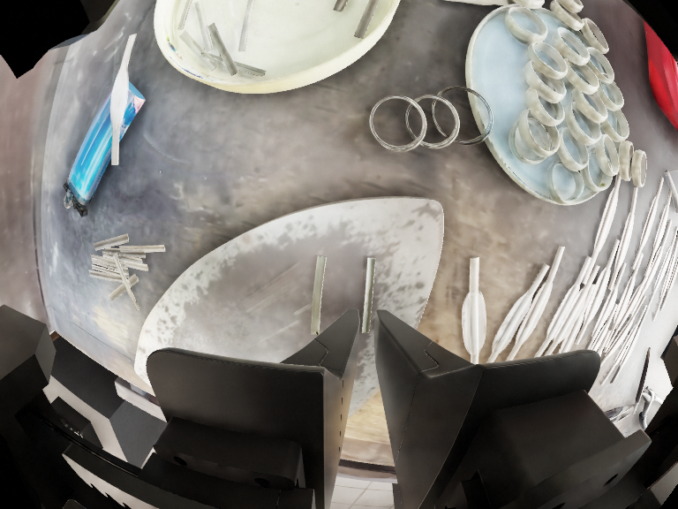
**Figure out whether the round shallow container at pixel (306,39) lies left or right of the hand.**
The answer is left.

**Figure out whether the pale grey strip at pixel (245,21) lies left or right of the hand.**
The answer is left.

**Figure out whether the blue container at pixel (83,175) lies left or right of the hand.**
The answer is left.

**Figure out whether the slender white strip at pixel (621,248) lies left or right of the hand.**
The answer is right.

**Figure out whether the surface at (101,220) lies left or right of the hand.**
The answer is left.

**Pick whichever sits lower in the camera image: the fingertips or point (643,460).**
In the camera image, point (643,460) appears lower than the fingertips.

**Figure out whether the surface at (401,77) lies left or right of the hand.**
The answer is right.

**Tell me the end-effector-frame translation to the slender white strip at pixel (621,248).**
Move 15.6 cm right, 2.9 cm up and 1.3 cm forward.

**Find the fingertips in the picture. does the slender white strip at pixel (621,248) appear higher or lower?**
The slender white strip at pixel (621,248) is higher in the picture.

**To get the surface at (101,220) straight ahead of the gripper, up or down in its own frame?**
In the gripper's frame, pointing straight at the surface at (101,220) requires the gripper to move up.

